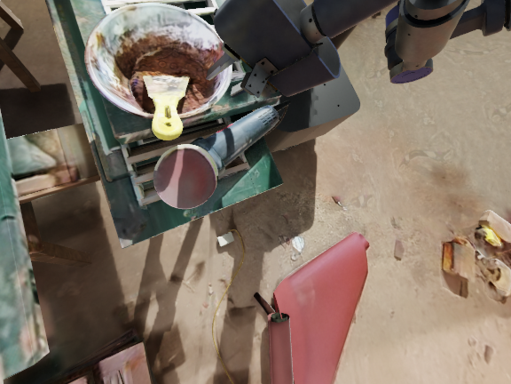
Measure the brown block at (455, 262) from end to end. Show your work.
Physical size ≈ 24.1 cm
Edge pixels: (454, 277), (457, 243)
Size in the image = √((457 - 454)² + (277 - 243)²) = 34 px
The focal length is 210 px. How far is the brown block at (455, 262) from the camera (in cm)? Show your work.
Distance from the camera = focal length · physical size / size in the image = 210 · 24.1 / 34 = 148.9 cm
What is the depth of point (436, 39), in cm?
29.1
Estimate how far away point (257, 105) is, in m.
0.47
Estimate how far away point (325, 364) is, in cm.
110.1
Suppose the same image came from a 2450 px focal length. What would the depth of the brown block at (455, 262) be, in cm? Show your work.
Distance from the camera = focal length · physical size / size in the image = 2450 · 24.1 / 34 = 1736.6 cm
